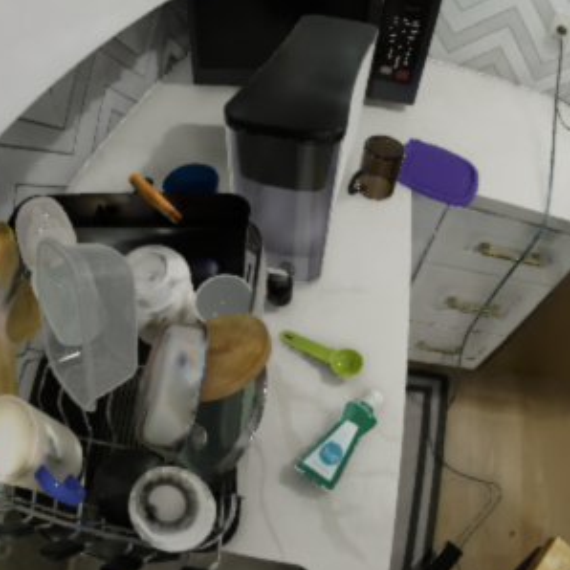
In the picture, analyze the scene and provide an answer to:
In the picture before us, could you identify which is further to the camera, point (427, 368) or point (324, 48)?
point (427, 368)

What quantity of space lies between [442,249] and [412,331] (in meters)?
0.400

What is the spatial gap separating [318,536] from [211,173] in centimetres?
47.0

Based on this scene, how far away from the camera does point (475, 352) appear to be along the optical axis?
1.236 meters

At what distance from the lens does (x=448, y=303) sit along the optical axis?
1.009 metres

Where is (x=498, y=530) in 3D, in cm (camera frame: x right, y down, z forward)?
(74.5, 90.6, 110.2)

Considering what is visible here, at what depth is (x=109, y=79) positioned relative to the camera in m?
0.697

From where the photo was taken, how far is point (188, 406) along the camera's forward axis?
288mm

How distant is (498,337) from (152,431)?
1132 millimetres

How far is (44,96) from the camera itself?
21.07 inches

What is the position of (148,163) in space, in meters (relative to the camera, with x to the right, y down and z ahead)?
(-0.266, -0.229, 0.710)

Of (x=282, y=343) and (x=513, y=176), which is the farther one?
(x=513, y=176)

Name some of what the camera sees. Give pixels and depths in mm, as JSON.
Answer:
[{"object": "brown mug", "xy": [377, 184], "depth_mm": 633}, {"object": "dish soap", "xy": [347, 431], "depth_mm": 417}, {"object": "clear plastic container", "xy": [73, 343], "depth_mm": 393}]

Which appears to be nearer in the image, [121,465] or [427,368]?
[121,465]

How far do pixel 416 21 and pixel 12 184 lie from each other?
2.593ft

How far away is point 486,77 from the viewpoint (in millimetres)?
1018

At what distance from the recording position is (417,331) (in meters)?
1.180

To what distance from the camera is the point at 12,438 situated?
28.0cm
